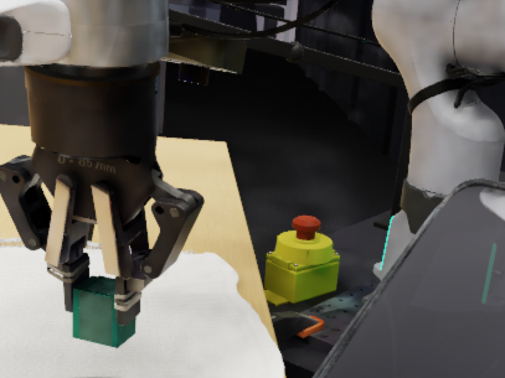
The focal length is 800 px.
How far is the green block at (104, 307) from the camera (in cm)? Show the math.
True size ≈ 4.8 cm
Opposite edges: (102, 344), (106, 276)
Size in pixels = sqrt((106 - 102)^2 + (344 - 276)^2) = 68 px
Depth = focal length * true size / size in pixels = 800 * 4.8 / 68 = 56.5 cm
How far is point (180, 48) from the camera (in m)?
0.509
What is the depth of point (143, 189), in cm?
49.1
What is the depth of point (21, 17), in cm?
41.3
